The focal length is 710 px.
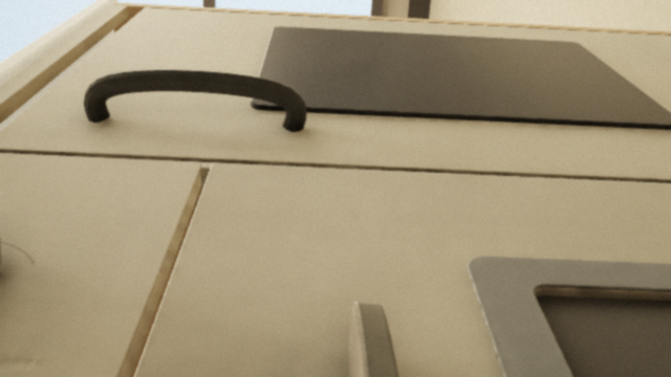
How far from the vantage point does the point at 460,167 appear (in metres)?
0.272

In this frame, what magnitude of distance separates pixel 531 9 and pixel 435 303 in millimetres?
1696

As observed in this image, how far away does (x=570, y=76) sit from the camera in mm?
388

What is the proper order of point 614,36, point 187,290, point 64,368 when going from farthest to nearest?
point 614,36, point 187,290, point 64,368

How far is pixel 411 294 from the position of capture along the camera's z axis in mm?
186

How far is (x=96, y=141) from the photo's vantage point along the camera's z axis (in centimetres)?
27.5

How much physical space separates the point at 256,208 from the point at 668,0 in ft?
3.372

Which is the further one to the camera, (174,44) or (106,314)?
(174,44)

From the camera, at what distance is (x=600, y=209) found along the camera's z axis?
0.239 metres

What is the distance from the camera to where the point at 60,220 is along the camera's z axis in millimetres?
217

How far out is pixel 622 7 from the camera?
4.013 ft

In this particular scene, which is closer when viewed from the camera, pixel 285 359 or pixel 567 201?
pixel 285 359

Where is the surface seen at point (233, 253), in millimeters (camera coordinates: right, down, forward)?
(-29, 18, 200)

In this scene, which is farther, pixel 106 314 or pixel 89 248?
pixel 89 248

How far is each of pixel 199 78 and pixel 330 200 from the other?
89mm

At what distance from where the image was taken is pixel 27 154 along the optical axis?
0.260 meters

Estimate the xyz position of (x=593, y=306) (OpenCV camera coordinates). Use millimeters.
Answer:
(69, 32, 190)

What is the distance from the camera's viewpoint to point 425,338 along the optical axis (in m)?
0.169

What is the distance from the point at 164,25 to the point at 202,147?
208 mm

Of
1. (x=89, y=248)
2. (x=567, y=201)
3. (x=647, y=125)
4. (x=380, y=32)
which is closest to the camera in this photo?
(x=89, y=248)

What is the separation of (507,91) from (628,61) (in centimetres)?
12.7

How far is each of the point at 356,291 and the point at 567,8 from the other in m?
1.448

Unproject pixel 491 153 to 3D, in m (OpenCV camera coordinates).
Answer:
(0.063, -0.014, 0.286)
